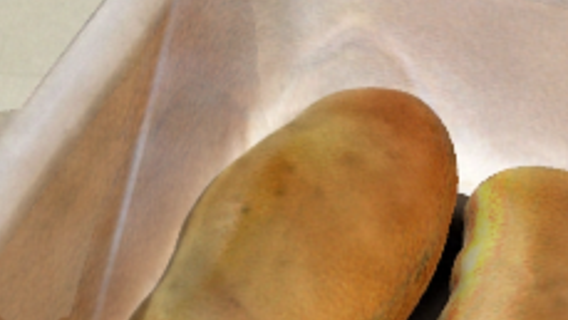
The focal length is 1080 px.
<question>Is the surface at 549,224 less than 49 cm away from where the picture was taken? Reply YES or NO.</question>
<answer>YES</answer>
<question>Please give distance of the surface at 221,279 from the surface at 435,147.</question>
<answer>7.8 cm</answer>
<question>Given 15 cm, is the surface at 435,147 nearer the camera than that? Reply YES or NO.</question>
<answer>NO</answer>
<question>Please report the distance between the lens and the surface at 266,226.</question>
<answer>27.5 cm</answer>
<question>So how far is the surface at 266,226 from the surface at 363,122?</question>
<answer>4.7 cm</answer>
